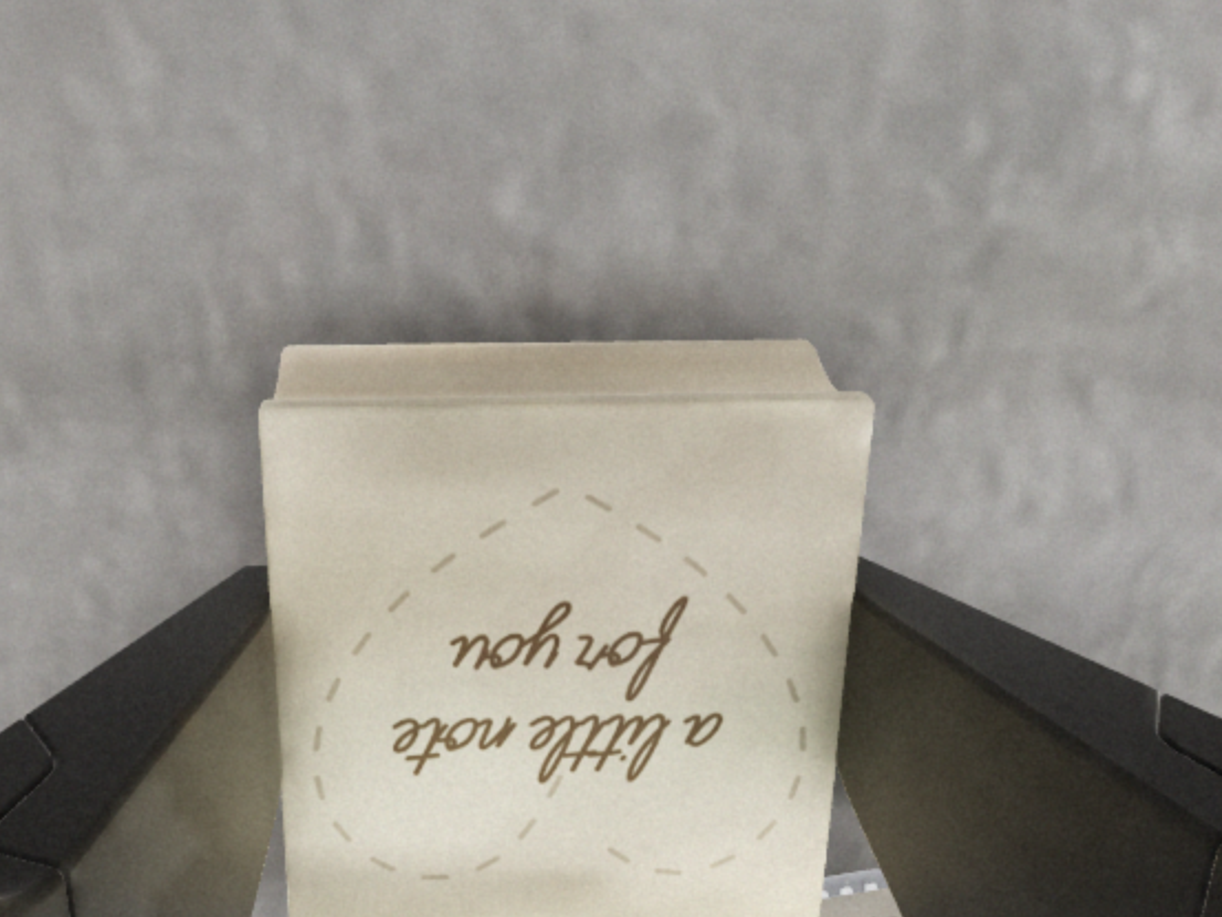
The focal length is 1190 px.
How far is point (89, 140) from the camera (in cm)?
12.7
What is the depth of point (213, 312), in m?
0.132
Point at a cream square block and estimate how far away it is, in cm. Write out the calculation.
Pixel: (518, 736)
Endpoints: (274, 639), (848, 631)
Size in pixels = √((848 - 274)² + (639 - 631)²) = 574 px
True size ≈ 4.8 cm
Distance = focal length × true size / size in pixels = 1190 × 4.8 / 574 = 10.0 cm
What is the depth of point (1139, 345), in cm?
13.4
